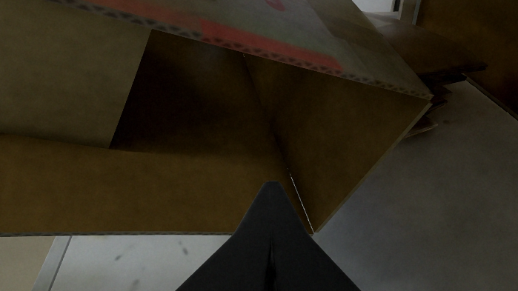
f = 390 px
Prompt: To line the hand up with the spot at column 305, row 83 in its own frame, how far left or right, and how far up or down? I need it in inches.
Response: right by 0.6; down by 0.5

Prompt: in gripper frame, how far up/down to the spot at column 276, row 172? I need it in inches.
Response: down by 2.0

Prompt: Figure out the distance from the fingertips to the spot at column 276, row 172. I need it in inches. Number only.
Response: 3.6

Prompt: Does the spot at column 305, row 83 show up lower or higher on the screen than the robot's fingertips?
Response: Higher

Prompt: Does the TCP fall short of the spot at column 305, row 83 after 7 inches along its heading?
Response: No

